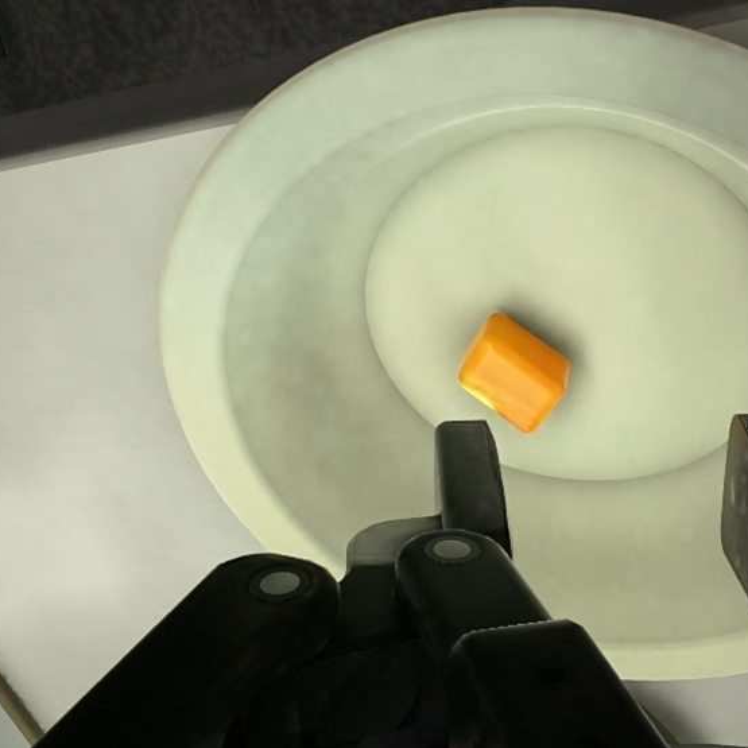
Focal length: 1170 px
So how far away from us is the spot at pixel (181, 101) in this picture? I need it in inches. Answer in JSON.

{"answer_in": 10.1}

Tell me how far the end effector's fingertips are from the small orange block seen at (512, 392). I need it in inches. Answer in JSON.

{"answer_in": 3.1}

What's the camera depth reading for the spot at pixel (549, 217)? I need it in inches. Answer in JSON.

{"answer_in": 9.3}

